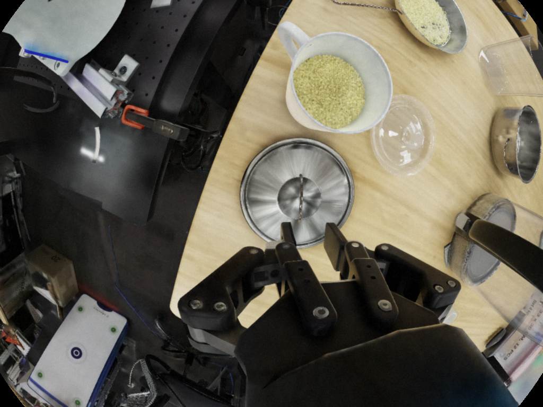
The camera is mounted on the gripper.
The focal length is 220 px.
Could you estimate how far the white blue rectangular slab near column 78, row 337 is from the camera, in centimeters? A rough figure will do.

91 cm.

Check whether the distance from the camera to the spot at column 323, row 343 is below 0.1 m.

Yes.

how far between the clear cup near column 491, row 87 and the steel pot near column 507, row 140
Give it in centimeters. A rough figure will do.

9 cm.

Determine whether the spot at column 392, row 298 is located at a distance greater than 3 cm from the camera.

Yes.

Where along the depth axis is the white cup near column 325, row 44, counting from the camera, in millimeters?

128 mm.

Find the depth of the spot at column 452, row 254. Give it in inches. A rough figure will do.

10 in.

